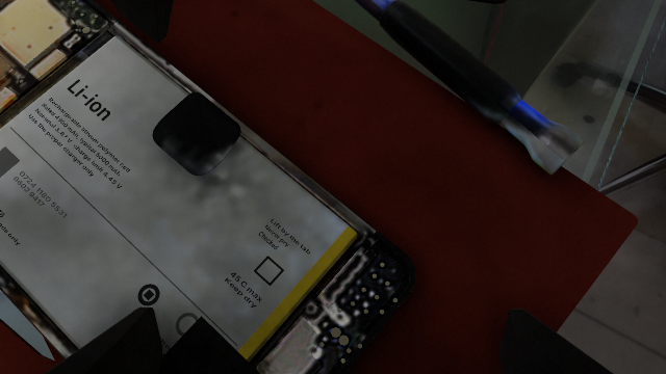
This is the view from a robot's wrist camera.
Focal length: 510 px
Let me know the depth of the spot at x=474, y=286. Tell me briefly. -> Maybe 129 millimetres.
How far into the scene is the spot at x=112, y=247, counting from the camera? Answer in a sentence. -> That's 125 millimetres.
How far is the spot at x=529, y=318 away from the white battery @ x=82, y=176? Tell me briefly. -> 112 millimetres or so.
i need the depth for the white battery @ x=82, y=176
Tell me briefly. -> About 132 millimetres.
